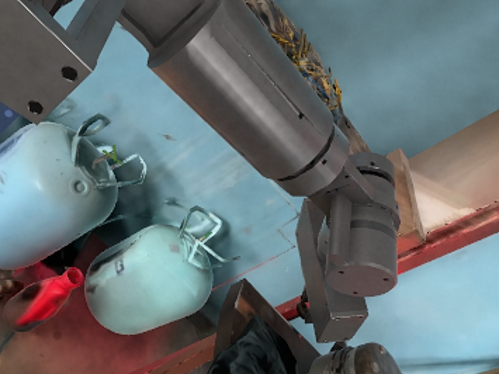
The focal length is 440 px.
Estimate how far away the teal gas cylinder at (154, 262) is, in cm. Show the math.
True size ≈ 22.7 cm
Endpoints: (139, 232), (181, 317)
Apparent size = √((181 − 139)² + (317 − 232)²) = 95 px
Distance from the camera = focal length × true size ÷ apparent size = 440 × 22.7 ÷ 95 = 105.1 cm
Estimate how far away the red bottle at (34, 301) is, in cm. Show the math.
True size ≈ 8.5 cm
Endpoints: (25, 287), (47, 320)
Apparent size = √((47 − 25)² + (320 − 287)²) = 40 px
Distance from the camera = focal length × true size ÷ apparent size = 440 × 8.5 ÷ 40 = 93.5 cm
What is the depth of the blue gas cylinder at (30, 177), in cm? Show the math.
True size ≈ 23.8 cm
Endpoints: (3, 142), (77, 238)
Apparent size = √((77 − 3)² + (238 − 142)²) = 121 px
Distance from the camera = focal length × true size ÷ apparent size = 440 × 23.8 ÷ 121 = 86.5 cm
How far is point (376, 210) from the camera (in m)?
0.36
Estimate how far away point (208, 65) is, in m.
0.25
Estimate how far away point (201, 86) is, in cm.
26.0
